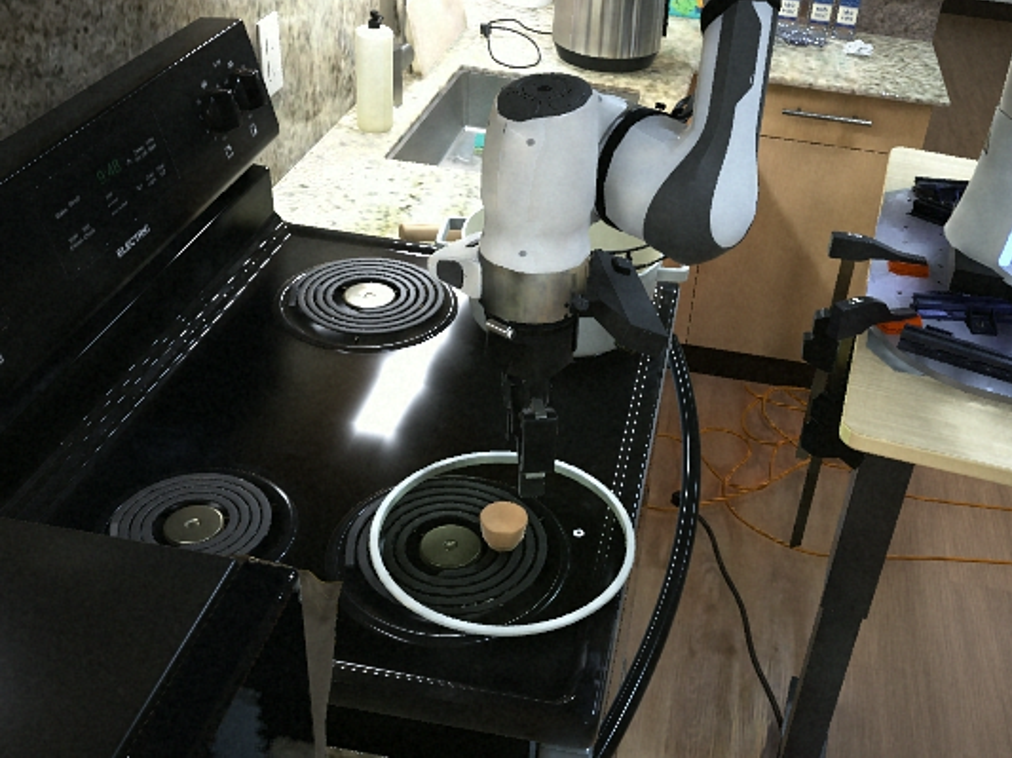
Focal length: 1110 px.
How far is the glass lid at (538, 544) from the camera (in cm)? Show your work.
Physical size ≈ 24.3 cm
Endpoints: (370, 544), (633, 544)
Size in pixels = 633 − 370 = 263 px
Depth = focal length × physical size ÷ size in pixels = 1110 × 24.3 ÷ 263 = 102.6 cm
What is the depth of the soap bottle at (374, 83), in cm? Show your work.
Physical size ≈ 21.3 cm
Endpoints: (374, 9), (374, 132)
Size in pixels = 132 − 9 = 123 px
Depth = focal length × physical size ÷ size in pixels = 1110 × 21.3 ÷ 123 = 192.2 cm
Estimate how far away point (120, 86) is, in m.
1.176
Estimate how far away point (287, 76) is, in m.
1.772
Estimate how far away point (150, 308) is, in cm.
123.2
